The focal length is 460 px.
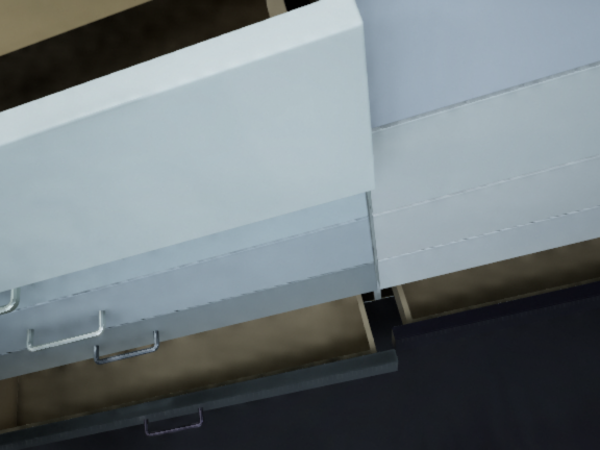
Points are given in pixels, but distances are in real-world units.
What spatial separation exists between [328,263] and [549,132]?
0.263 m

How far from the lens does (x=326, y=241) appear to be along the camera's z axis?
486 millimetres

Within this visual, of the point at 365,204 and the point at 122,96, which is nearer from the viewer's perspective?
the point at 122,96

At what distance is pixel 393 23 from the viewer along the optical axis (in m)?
0.237

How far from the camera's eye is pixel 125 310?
560 mm

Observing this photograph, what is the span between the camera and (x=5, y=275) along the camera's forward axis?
29.9 cm

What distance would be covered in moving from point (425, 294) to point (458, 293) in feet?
0.175

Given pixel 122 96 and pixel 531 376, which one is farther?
pixel 531 376

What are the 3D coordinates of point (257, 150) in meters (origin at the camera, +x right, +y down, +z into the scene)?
(-0.022, -0.038, 0.232)

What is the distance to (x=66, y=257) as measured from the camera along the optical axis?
0.294 m

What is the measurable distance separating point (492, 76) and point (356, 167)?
106 millimetres

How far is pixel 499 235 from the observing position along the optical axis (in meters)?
0.588

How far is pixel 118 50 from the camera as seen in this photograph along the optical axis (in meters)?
0.361

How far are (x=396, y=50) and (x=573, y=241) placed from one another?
546mm

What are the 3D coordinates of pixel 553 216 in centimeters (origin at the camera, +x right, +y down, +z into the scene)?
(29.1, -1.0, 56.1)

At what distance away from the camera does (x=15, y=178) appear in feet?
0.683

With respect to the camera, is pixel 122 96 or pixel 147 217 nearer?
pixel 122 96
